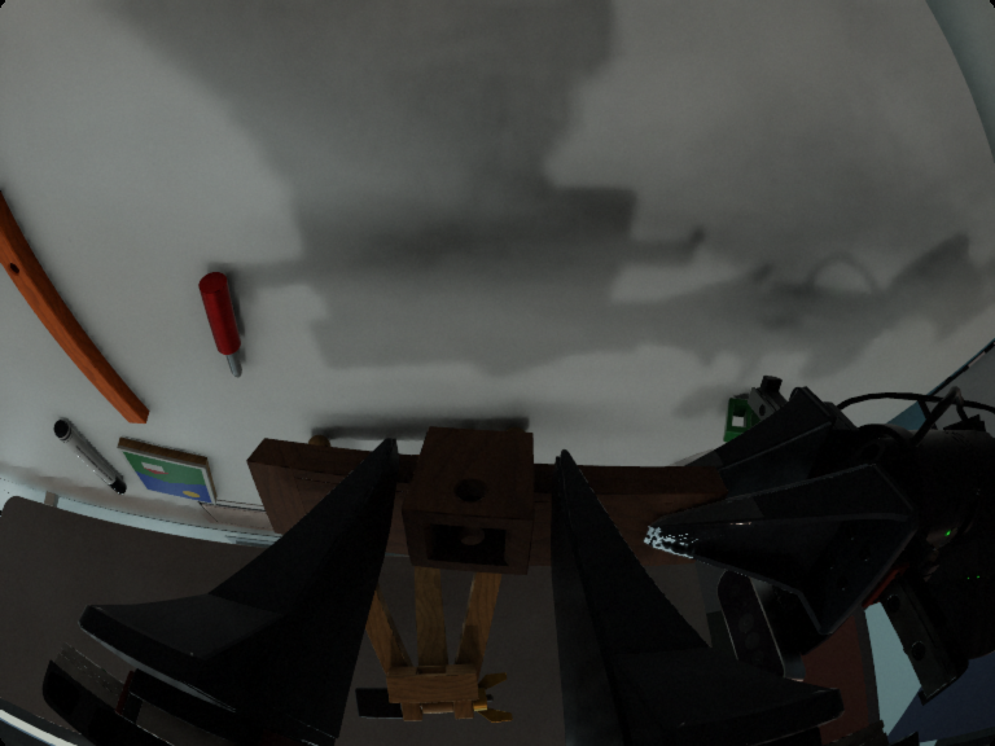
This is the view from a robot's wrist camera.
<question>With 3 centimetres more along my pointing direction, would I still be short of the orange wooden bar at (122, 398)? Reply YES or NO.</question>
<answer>YES</answer>
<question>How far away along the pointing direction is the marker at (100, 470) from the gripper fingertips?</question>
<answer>About 6.8 centimetres</answer>
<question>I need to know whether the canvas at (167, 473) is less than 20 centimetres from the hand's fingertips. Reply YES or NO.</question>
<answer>NO</answer>
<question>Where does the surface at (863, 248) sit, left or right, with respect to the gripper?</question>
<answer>Right</answer>
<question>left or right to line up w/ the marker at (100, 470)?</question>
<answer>Left</answer>
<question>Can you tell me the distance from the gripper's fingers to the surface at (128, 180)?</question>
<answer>About 15.3 centimetres</answer>
